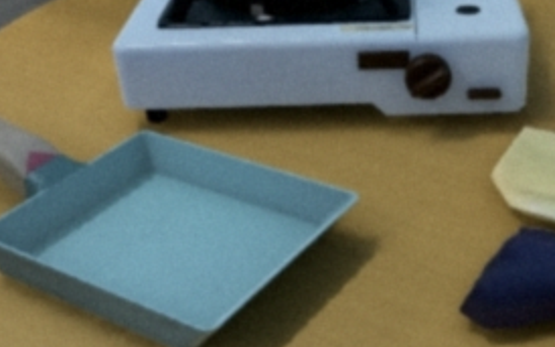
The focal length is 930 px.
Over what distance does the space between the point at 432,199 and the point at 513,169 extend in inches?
2.55

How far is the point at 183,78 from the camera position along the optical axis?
2.537ft

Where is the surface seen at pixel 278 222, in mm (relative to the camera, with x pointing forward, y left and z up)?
(666, -1, -34)

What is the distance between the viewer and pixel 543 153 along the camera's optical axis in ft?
2.274

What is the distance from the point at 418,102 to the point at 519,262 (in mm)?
217

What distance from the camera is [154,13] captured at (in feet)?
2.697

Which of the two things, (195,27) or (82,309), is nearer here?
(82,309)

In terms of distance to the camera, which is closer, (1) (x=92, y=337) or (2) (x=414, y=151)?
(1) (x=92, y=337)

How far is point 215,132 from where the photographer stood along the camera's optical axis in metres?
0.794

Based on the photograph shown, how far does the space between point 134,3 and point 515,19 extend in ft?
1.605

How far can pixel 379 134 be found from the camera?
768 mm

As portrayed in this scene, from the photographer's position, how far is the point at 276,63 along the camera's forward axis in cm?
75.8

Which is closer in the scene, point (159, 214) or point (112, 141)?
point (159, 214)

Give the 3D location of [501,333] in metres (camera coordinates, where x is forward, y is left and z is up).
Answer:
(0.548, -0.133, -0.096)

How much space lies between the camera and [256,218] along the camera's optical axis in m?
0.673

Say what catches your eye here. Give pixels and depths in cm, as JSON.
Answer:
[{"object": "white portable stove", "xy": [387, 70], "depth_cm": 75.0}, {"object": "dark blue cloth", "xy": [549, 281], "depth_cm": 56.1}, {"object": "light blue square pan", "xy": [185, 270], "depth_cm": 62.6}]

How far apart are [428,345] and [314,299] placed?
8.3 centimetres

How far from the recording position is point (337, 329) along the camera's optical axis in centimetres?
56.6
